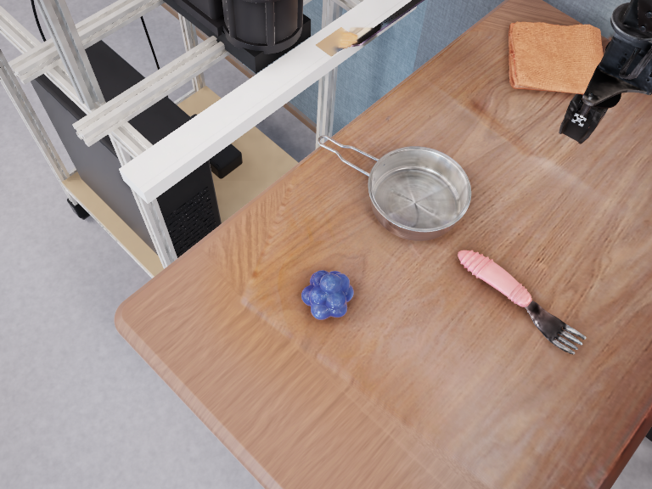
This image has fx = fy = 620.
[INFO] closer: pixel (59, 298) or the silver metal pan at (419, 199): The silver metal pan at (419, 199).
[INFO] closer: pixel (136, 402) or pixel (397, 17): Pixel (397, 17).
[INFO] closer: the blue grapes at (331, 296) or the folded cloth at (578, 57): The blue grapes.
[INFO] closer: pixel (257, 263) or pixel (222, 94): Pixel (257, 263).
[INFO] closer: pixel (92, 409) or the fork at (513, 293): The fork at (513, 293).
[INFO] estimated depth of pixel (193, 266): 0.574 m.
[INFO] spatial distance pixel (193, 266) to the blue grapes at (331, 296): 0.137 m.
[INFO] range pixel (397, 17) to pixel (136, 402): 0.816 m.
